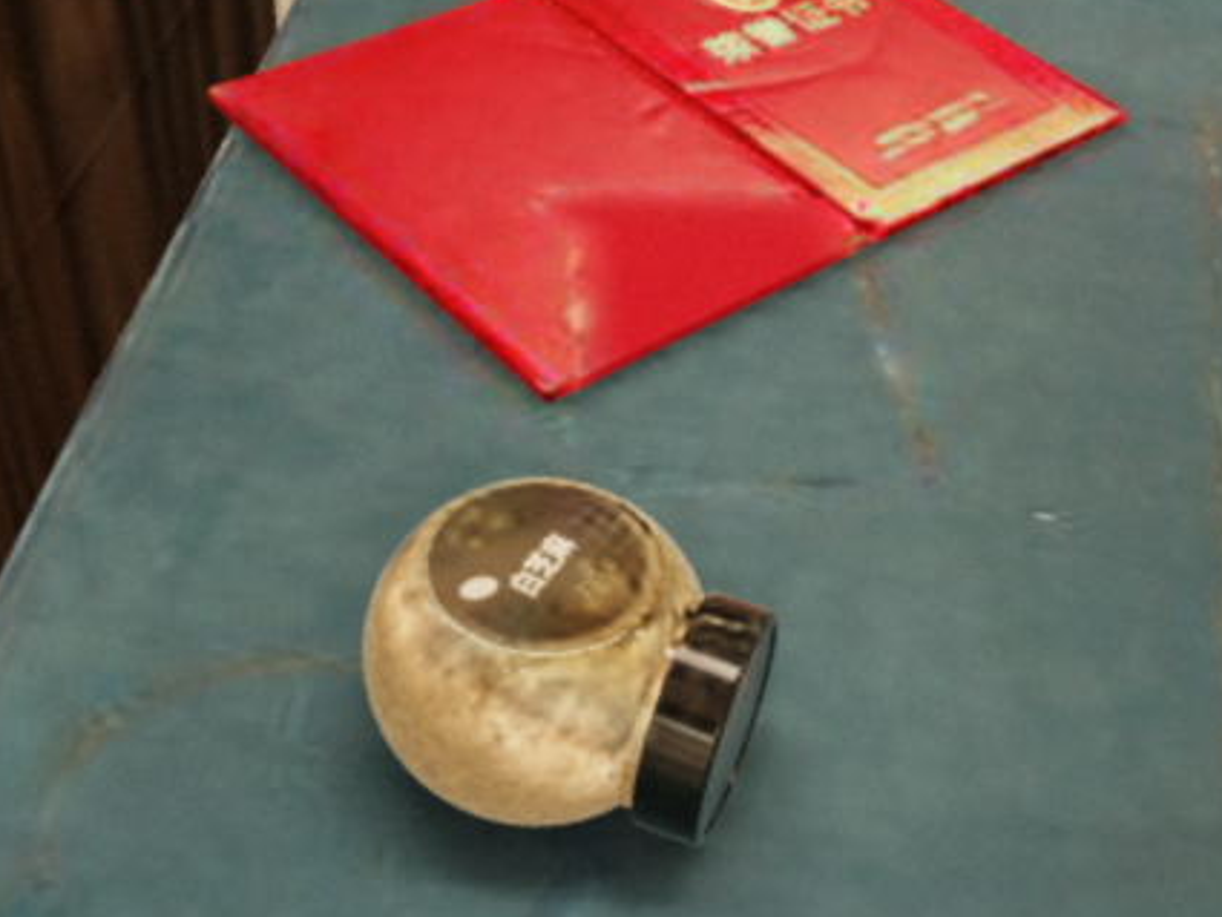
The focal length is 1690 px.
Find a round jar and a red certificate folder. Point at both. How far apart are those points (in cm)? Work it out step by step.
Round jar: pixel (504, 662), depth: about 41.4 cm
Red certificate folder: pixel (634, 142), depth: about 68.1 cm
Gap in the image plane: about 19.4 cm
Depth gap = 68.1 - 41.4 = 26.7 cm
Distance = sqrt(gap in the image plane^2 + depth gap^2) = sqrt(19.4^2 + 26.7^2) = 33.0 cm
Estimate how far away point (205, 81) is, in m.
1.254
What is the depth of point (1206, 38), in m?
0.797
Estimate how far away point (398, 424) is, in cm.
56.7
